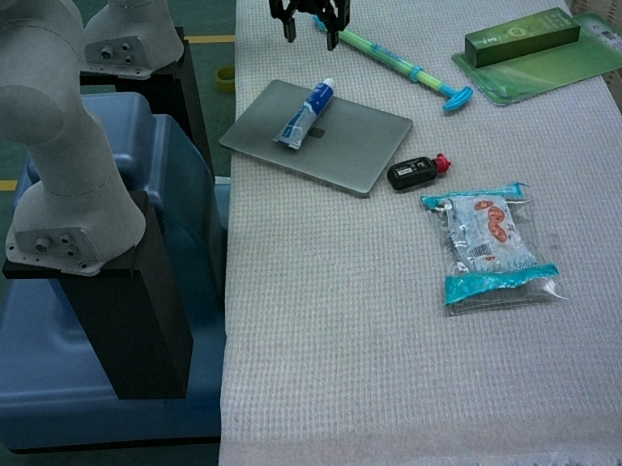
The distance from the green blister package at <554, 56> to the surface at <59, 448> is 1.38 m.
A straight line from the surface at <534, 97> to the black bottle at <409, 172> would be 0.35 m long.
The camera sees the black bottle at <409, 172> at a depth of 1.22 m.
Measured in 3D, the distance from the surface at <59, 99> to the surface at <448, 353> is 0.62 m.
